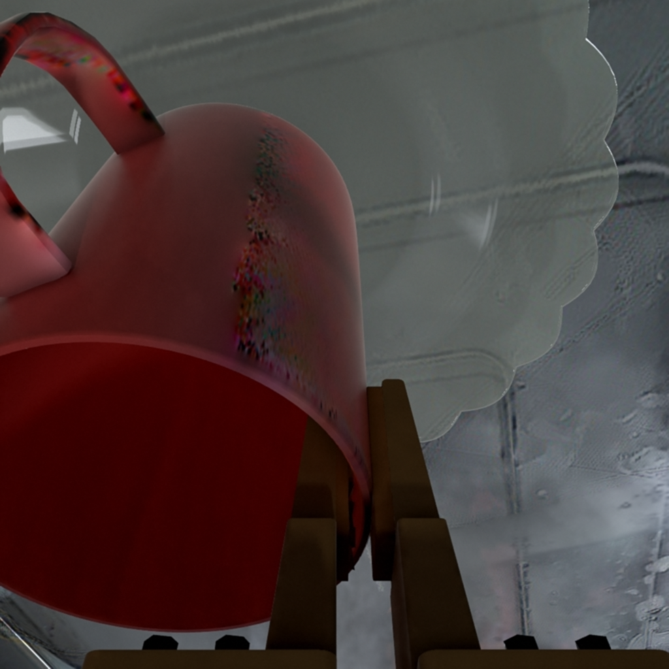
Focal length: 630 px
camera-nearest of the spot at pixel (530, 427) and the spot at pixel (37, 358):
The spot at pixel (37, 358)
farther of the spot at pixel (627, 631) and the spot at pixel (667, 458):
The spot at pixel (627, 631)
the spot at pixel (50, 631) distance to camera:
15.8 inches
the spot at pixel (627, 631) to the spot at pixel (50, 631) straight line:
14.1 inches
measured depth of the spot at pixel (580, 428):
11.0 inches
camera-to-spot at pixel (494, 632) distance:
15.1 inches
